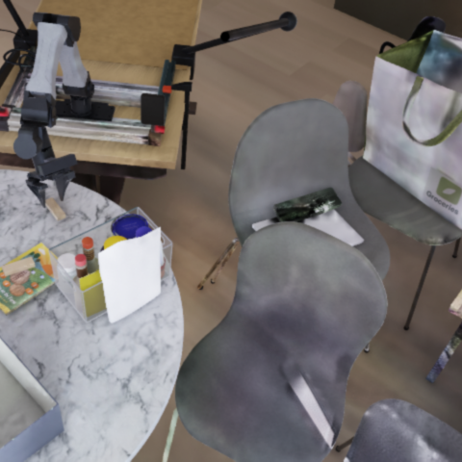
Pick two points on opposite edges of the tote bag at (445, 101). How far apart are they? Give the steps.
Actual span: about 57.9 cm
Endpoints: (435, 211), (452, 35)
Span in the image = sqrt((452 - 435)^2 + (211 - 35)^2) = 177 px
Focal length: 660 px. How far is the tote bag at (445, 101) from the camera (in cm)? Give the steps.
Distance from the camera = focal length * actual span / span in the image = 660 * 57.9 / 177 = 215.9 cm
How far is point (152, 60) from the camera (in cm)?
232.9
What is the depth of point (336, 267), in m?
1.713
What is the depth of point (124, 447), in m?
1.345
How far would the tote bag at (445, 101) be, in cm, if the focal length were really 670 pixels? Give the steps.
Distance from the camera = focal length * actual span / span in the image = 670 * 57.9 / 177 = 219.2 cm
